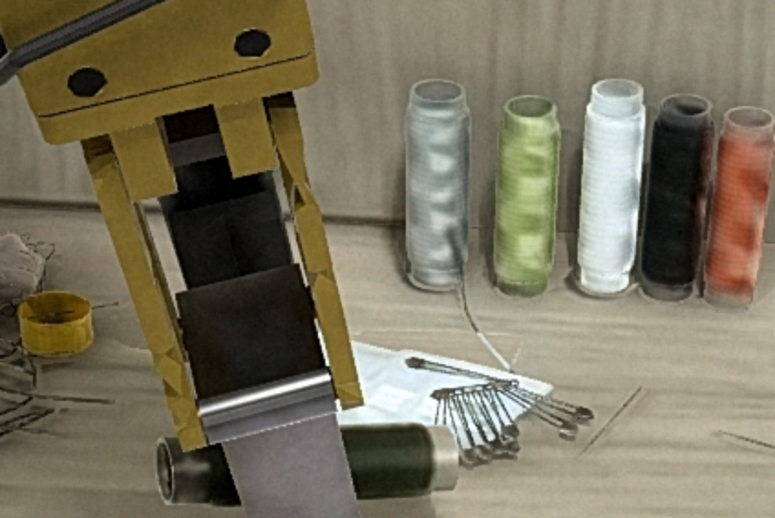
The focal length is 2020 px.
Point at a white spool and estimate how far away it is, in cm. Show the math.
Pixel: (616, 235)
Edge pixels: (604, 292), (618, 79)
Span in pixels = √((618 − 604)² + (292 − 79)²) = 213 px
Real span ≈ 6.0 cm
Depth = focal length × real span ÷ span in pixels = 2020 × 6.0 ÷ 213 = 56.9 cm
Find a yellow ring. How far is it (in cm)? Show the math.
Pixel: (59, 301)
Edge pixels: (20, 324), (91, 320)
Span in pixels = √((91 − 20)² + (324 − 320)²) = 71 px
Real span ≈ 1.8 cm
Depth = focal length × real span ÷ span in pixels = 2020 × 1.8 ÷ 71 = 51.2 cm
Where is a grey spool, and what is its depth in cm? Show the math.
Pixel: (434, 198)
Edge pixels: (438, 79), (438, 287)
Span in pixels = 287 − 79 = 208 px
Real span ≈ 5.8 cm
Depth = focal length × real span ÷ span in pixels = 2020 × 5.8 ÷ 208 = 56.3 cm
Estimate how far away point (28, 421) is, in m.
0.49
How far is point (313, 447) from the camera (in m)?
0.38
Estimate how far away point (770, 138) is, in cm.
53.4
